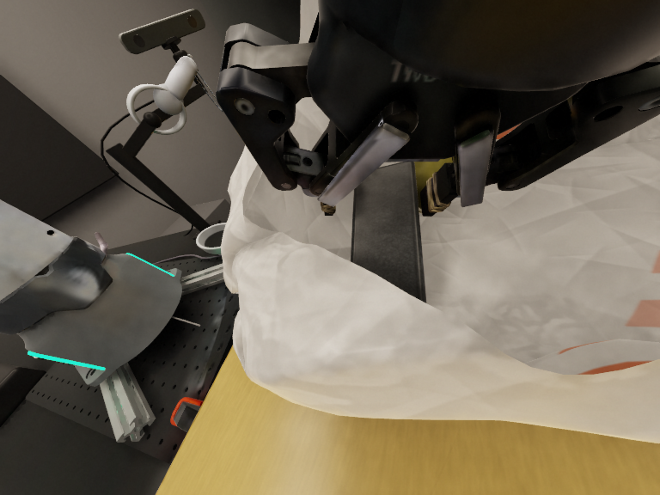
the point at [14, 271] distance from viewpoint (inches): 7.8
camera-to-point at [220, 472] distance (inches): 5.2
the point at [636, 124] depth (inches): 2.6
nearer to lens (the point at [176, 278] / the point at [388, 284]): point at [388, 284]
